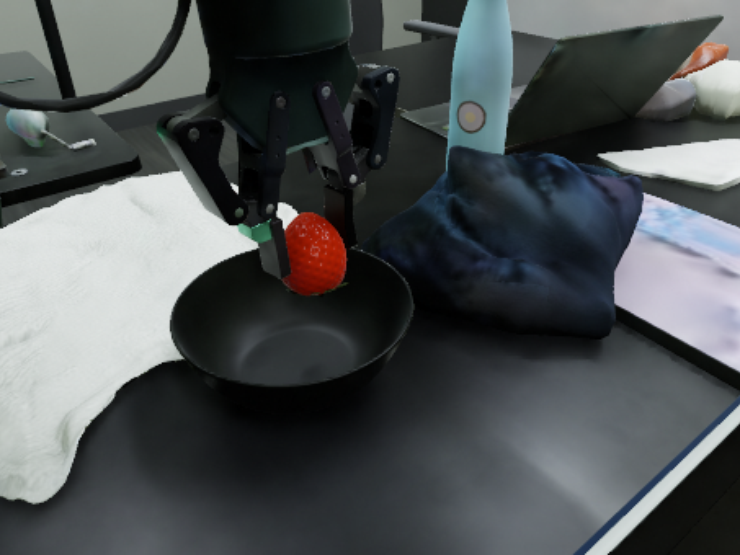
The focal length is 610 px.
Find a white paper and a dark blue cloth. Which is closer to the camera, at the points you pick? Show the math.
White paper: pixel (688, 160), depth ≈ 79.3 cm
Dark blue cloth: pixel (539, 234), depth ≈ 48.3 cm
Compare the depths: 48.3 < 79.3
Closer to the camera: dark blue cloth
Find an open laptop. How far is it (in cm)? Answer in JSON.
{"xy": [606, 66], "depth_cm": 76.9}
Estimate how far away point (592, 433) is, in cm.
41.0
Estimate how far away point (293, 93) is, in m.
0.310
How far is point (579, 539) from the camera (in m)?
0.344
